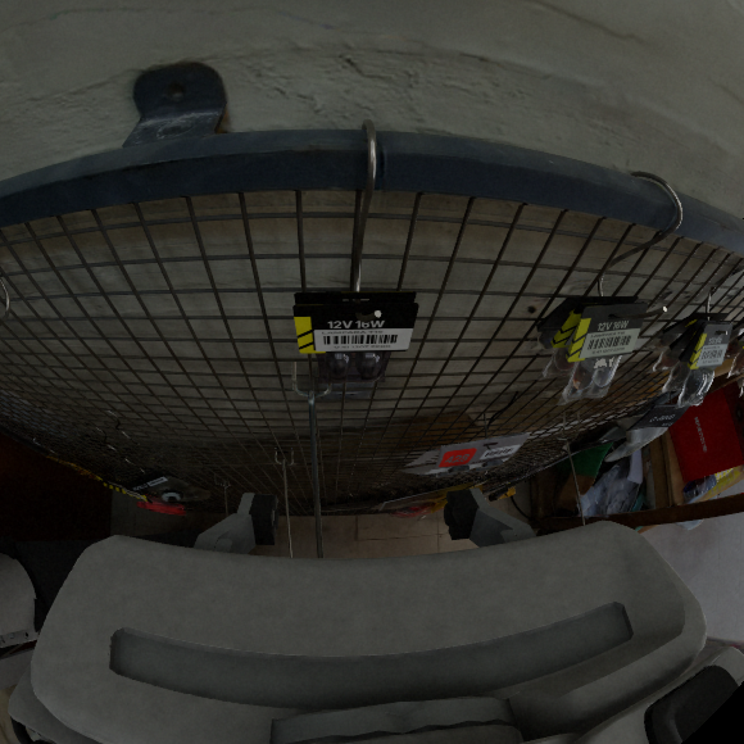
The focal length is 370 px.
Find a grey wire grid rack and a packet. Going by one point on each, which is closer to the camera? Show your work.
Grey wire grid rack: pixel (202, 157), depth ≈ 12.0 cm
Packet: pixel (353, 338), depth ≈ 18.7 cm
Comparison: 12.0 < 18.7
Answer: grey wire grid rack
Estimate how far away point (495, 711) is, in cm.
4.2
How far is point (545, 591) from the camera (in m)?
0.078
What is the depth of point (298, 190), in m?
0.137
